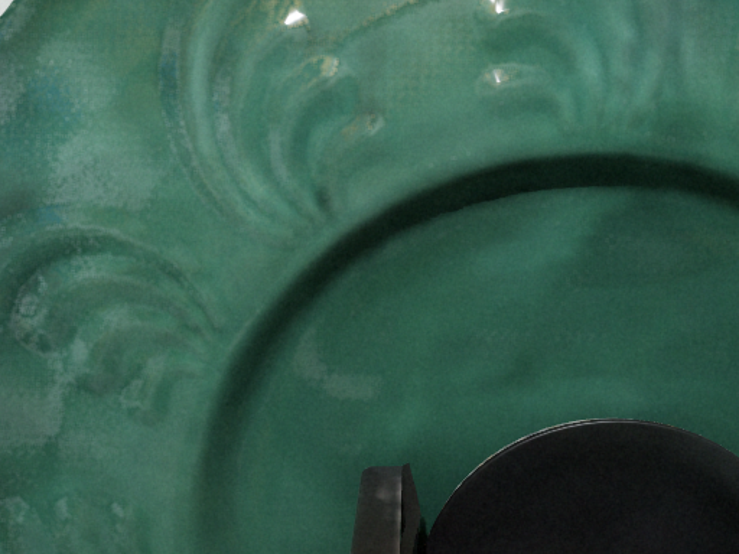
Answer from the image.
what is distance of the surface at column 318, row 426 to the camera
Answer: 17 cm
Report the depth value at the surface at column 90, row 540.
Answer: 17 cm
Estimate how far from the lens the surface at column 269, row 251 is.
Answer: 15 cm
What's the length of the vector from the surface at column 90, row 540 to the surface at column 269, row 251?
Answer: 6 cm
